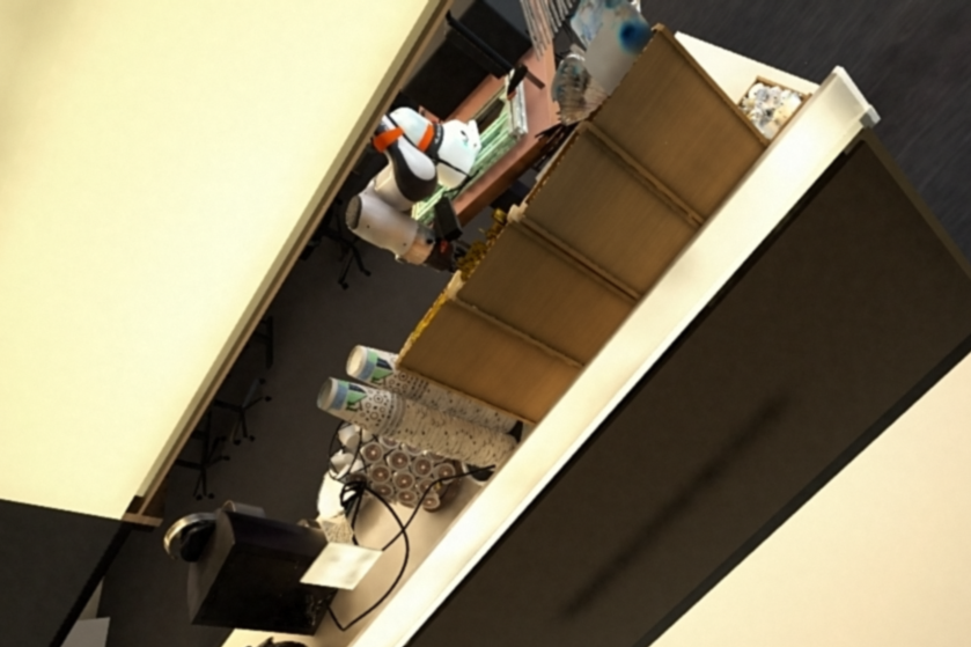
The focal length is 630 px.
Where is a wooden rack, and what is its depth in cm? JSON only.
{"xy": [603, 230], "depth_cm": 103.2}
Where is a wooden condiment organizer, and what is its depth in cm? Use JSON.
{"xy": [637, 110], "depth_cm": 92.6}
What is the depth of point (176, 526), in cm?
166.9
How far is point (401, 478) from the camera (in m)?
1.41
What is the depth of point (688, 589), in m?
1.83
